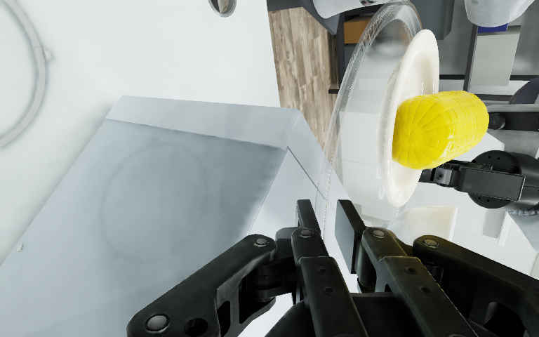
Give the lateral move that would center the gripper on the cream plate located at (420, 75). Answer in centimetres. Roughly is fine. 11cm right.
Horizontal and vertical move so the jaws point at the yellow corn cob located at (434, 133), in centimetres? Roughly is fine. 7cm right, 4cm up.
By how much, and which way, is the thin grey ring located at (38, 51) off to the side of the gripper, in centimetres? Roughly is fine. 25cm left.
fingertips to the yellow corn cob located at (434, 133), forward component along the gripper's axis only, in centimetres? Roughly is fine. 2cm.
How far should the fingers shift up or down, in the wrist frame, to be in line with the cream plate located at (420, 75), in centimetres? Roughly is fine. 7cm up.
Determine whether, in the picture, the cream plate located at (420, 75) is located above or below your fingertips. Above.
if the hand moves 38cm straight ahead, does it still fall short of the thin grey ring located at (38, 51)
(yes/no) No.
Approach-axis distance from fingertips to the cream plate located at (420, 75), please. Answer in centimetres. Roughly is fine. 13cm.
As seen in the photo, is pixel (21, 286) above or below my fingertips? Below.
